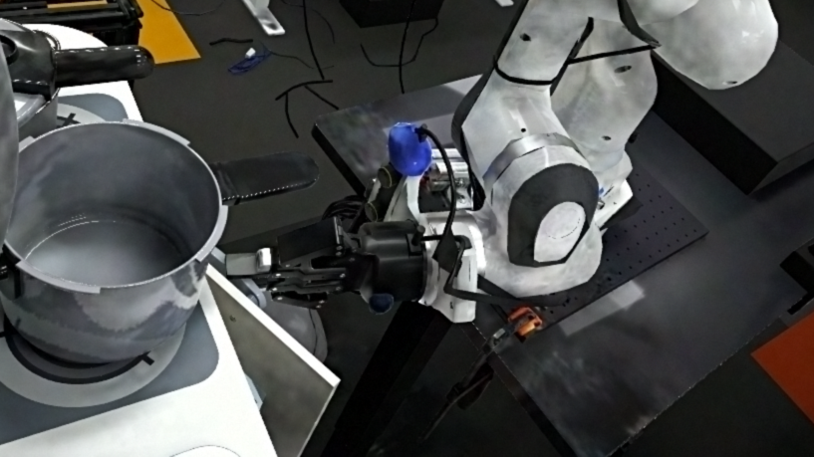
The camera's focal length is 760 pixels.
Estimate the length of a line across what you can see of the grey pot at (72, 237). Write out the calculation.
Physical span ~ 12.9 cm
Opposite edges: (42, 135), (203, 283)
Span in pixels = sqrt((203 - 42)**2 + (283 - 135)**2) = 219 px
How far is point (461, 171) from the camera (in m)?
1.07
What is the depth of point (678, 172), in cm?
133.3
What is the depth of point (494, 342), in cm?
89.7
